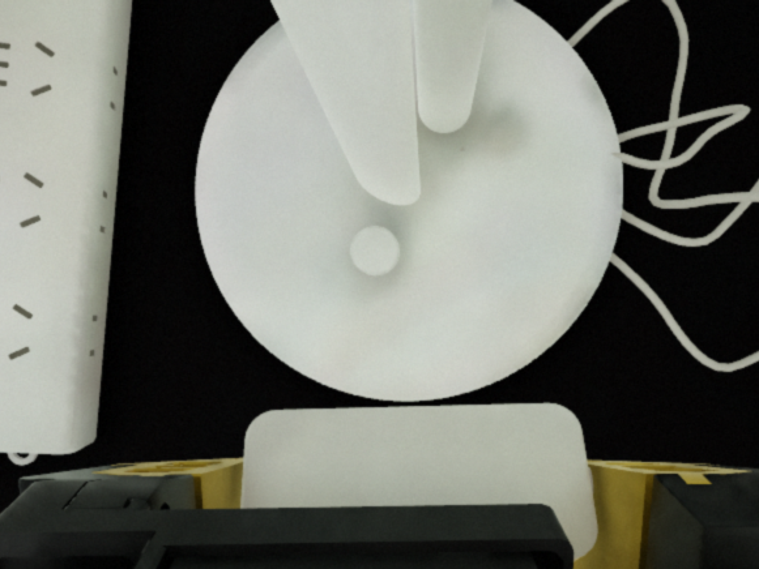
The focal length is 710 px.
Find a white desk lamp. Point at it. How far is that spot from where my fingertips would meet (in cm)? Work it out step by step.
Where the fingertips would meet: at (408, 491), depth ≈ 17.0 cm
White desk lamp: at (409, 223), depth ≈ 24.9 cm
Forward = object depth − fingertip depth = 24.9 − 17.0 = 7.9 cm
Right of the fingertips ≈ 0.3 cm
Down from the fingertips ≈ -7.4 cm
Straight-line distance = √(forward² + right² + down²) = √(7.9² + 0.3² + (-7.4)²) = 10.8 cm
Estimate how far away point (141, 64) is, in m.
0.274
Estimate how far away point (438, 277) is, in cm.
24.8
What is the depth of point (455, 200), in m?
0.248
